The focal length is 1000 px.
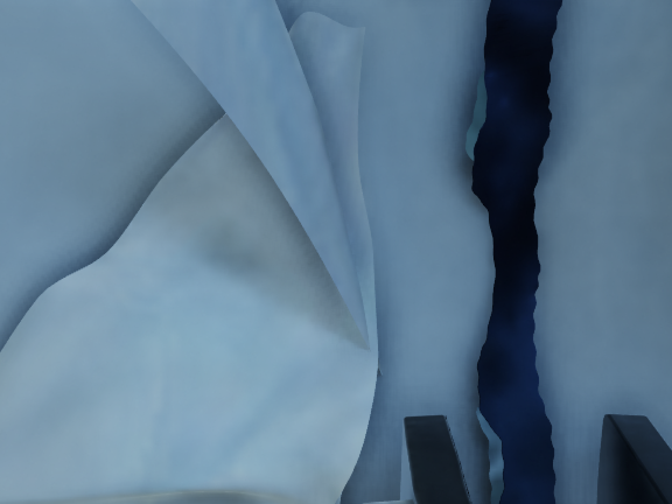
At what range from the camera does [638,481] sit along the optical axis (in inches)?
5.77

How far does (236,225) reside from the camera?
178 millimetres

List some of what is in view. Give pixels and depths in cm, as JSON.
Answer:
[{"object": "small dark blue strip", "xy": [520, 26], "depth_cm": 16.3}]

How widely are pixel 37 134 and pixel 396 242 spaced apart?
0.222 feet

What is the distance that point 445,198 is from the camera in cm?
18.1

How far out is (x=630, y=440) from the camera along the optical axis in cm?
15.4

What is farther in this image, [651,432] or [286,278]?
[286,278]

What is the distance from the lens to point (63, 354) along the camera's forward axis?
0.168 meters

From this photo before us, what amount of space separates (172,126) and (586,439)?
9.5 centimetres

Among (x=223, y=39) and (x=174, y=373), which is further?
(x=174, y=373)

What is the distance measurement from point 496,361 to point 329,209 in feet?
0.138

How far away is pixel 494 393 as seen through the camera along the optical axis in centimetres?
18.0

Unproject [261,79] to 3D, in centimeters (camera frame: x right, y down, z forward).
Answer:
(-1.1, -2.5, 14.6)

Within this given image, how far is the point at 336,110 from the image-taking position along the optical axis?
0.178m

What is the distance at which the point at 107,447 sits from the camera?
6.45 inches

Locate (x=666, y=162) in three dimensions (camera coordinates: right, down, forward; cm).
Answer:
(6.0, -1.6, 18.1)

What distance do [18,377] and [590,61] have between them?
116 millimetres

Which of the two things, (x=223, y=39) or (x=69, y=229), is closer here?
(x=223, y=39)
